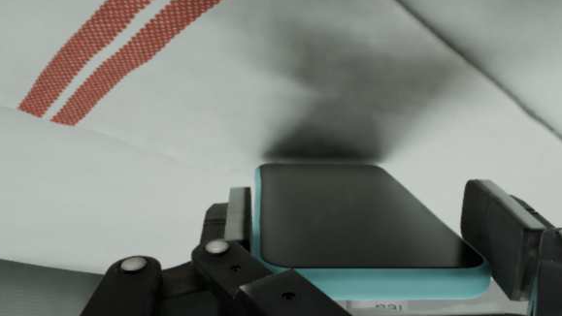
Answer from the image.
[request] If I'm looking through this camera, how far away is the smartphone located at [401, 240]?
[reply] 6.2in
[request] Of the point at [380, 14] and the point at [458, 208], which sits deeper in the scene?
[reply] the point at [458, 208]
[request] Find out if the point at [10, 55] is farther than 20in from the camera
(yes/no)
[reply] no
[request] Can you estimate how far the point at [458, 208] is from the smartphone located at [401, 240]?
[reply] 9.0in
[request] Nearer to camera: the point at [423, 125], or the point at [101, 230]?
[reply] the point at [423, 125]
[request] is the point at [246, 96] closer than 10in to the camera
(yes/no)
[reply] yes
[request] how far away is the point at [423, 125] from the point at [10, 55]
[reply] 6.8in
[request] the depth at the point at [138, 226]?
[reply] 16.3in
